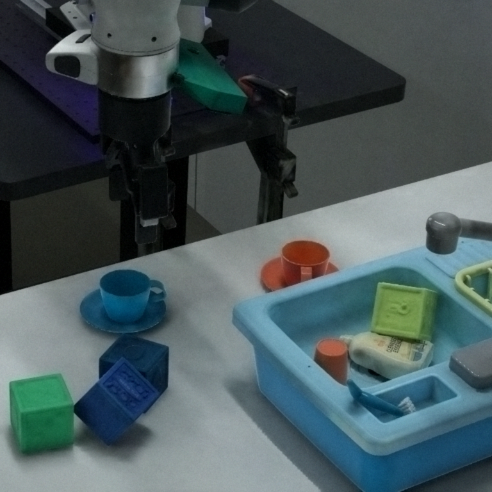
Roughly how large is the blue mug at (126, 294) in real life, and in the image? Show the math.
Actual span ≈ 7.2 cm
Edge pixels: (103, 301), (164, 285)
Span in pixels = √((164 - 103)² + (301 - 285)²) = 63 px
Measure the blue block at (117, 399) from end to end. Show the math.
Actual span ≈ 7.4 cm
Edge pixels: (89, 427), (142, 375)
Span in pixels = √((142 - 89)² + (427 - 375)²) = 74 px
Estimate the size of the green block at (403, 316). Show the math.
Actual span ≈ 5.4 cm
Edge pixels: (400, 336), (408, 286)
Span in pixels = √((408 - 400)² + (336 - 286)²) = 51 px
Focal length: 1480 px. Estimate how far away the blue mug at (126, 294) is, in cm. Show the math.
Distance from the camera = focal length · actual span / span in pixels = 1480 · 7.2 / 63 = 169.1 cm
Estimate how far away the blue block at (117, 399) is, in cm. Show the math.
Distance from the camera = focal length · actual span / span in pixels = 1480 · 7.4 / 74 = 148.0 cm
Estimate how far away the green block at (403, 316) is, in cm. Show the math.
Distance from the camera = focal length · actual span / span in pixels = 1480 · 5.4 / 51 = 156.7 cm
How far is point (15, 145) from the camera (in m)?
1.794
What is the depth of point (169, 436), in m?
1.504
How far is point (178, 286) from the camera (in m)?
1.749
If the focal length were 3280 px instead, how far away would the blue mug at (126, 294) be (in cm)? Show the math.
Distance from the camera = focal length · actual span / span in pixels = 3280 · 7.2 / 63 = 374.9 cm
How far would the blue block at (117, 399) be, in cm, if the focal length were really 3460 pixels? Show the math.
Distance from the camera = focal length · actual span / span in pixels = 3460 · 7.4 / 74 = 346.0 cm
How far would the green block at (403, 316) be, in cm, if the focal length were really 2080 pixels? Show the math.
Distance from the camera = focal length · actual span / span in pixels = 2080 · 5.4 / 51 = 220.2 cm
